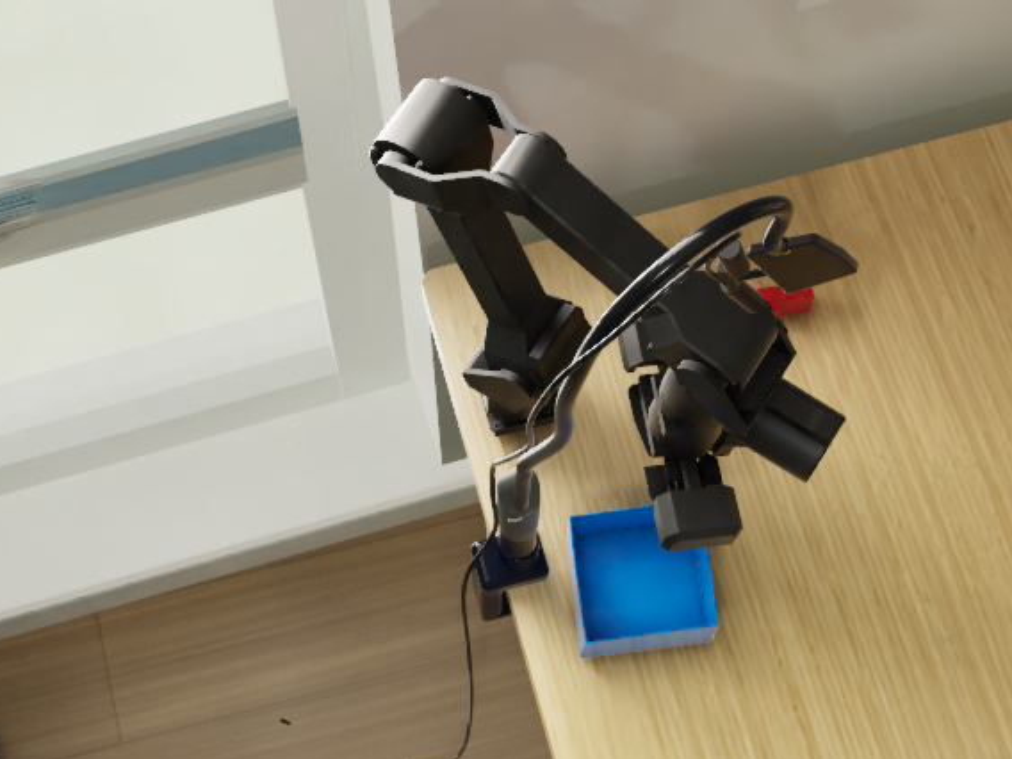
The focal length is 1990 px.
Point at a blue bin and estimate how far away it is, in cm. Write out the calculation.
Pixel: (617, 587)
Edges: (632, 507), (650, 650)
Span in pixels = sqrt((650 - 632)^2 + (650 - 507)^2) = 144 px
Physical span ≈ 11.7 cm
Depth = focal length * physical span / span in pixels = 1990 * 11.7 / 144 = 161.7 cm
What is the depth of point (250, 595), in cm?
242.4
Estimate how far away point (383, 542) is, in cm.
245.1
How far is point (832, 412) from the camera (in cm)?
143.6
